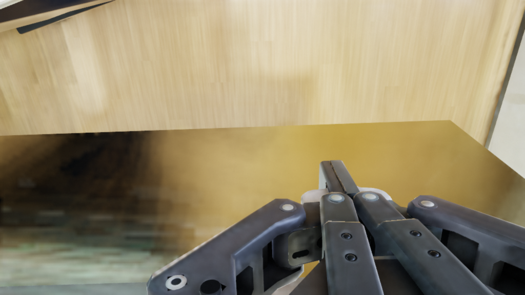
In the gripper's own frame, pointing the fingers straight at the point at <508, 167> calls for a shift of 0.141 m to the right and 0.023 m down.
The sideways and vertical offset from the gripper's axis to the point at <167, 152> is 0.111 m to the left and 0.026 m down.
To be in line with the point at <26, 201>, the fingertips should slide 0.189 m to the left.
